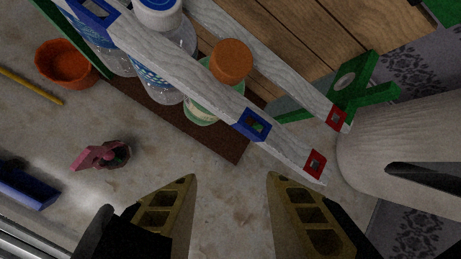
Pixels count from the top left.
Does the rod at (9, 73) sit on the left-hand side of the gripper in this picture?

yes

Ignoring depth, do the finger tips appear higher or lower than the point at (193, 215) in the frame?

higher

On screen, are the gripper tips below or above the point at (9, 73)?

below

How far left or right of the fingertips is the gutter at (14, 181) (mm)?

left: 314 mm

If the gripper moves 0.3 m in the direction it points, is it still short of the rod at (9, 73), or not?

no

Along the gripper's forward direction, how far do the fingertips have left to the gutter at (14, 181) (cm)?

7.3 cm

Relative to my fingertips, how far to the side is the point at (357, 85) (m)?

right: 0.123 m

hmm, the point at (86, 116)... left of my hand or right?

left

